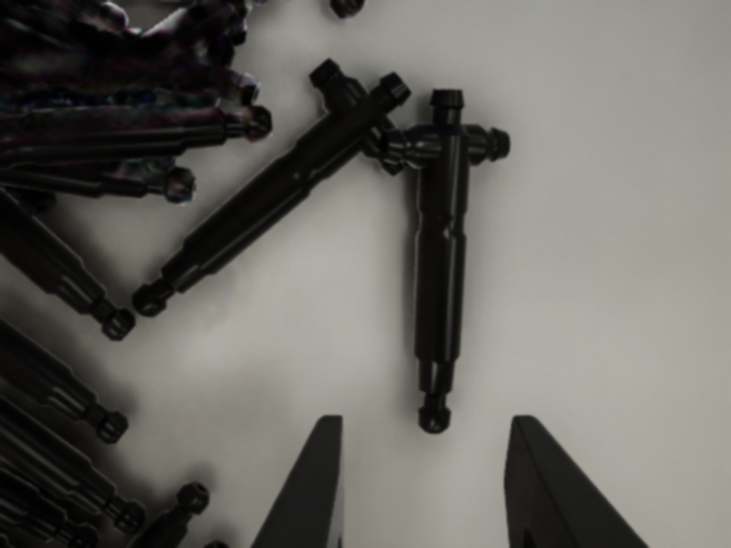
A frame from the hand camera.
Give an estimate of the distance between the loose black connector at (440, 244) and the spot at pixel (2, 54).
7.3 centimeters.

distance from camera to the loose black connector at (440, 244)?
13.6 centimeters.

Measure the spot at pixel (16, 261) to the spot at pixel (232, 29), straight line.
5.2 centimeters.

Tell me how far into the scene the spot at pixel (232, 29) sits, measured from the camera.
13.3 centimeters.

